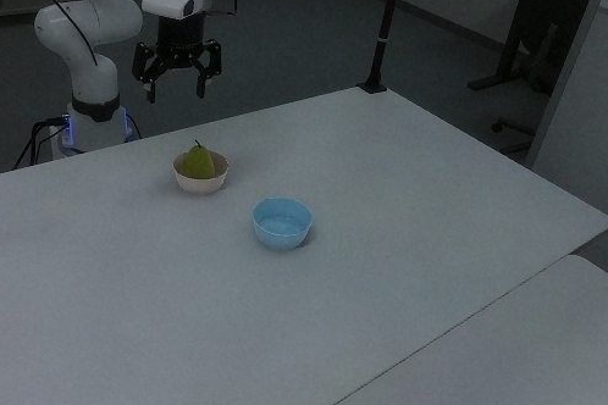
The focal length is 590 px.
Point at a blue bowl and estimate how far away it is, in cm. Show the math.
Position in the image: (275, 225)
Edges: (253, 223), (312, 223)
Apparent size = 312 - 253 = 59 px
Real size: about 11.6 cm
Distance from the camera = focal length * real size / apparent size = 590 * 11.6 / 59 = 116.0 cm
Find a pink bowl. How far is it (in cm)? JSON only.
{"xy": [224, 165], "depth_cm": 129.1}
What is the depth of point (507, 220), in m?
1.29
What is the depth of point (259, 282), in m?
1.04
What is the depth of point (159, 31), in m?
0.95
